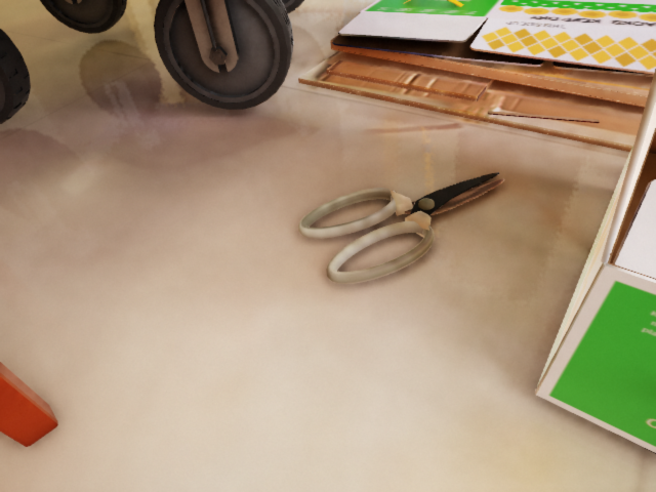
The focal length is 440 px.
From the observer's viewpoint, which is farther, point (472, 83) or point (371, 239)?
point (472, 83)

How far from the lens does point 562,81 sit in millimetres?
519

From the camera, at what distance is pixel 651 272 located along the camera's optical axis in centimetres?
19.1

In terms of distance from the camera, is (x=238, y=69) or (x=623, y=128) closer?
(x=623, y=128)

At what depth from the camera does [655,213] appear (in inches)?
8.86

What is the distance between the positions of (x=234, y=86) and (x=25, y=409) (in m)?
0.434

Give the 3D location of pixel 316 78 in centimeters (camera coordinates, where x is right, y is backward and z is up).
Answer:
(-1.7, -64.9, 24.6)

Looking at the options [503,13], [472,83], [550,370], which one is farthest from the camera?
[503,13]

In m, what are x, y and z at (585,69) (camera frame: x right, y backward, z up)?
(0.297, -0.511, 0.204)

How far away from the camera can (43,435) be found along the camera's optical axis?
303 mm

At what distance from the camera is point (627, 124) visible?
0.484 m

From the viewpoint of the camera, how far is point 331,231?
408 millimetres

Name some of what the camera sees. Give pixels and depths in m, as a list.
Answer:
- scissors (449, 193): 0.430 m

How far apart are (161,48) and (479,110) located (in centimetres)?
39.5

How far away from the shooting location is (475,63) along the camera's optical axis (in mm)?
567

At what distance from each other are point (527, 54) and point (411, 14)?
0.208 meters

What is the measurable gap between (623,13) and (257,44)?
480 millimetres

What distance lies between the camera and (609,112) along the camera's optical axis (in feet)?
1.658
